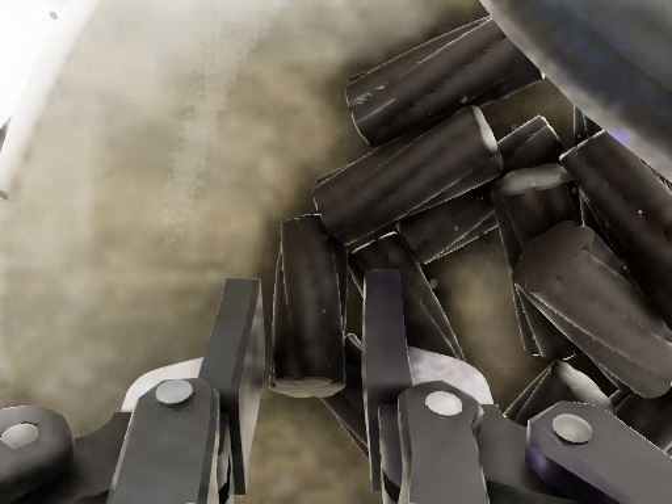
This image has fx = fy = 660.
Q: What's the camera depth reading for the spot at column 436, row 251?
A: around 145 mm
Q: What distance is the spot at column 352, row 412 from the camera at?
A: around 145 mm
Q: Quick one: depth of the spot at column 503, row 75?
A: around 126 mm
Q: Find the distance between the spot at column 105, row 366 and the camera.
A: around 124 mm
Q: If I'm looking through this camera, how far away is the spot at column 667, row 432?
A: around 128 mm
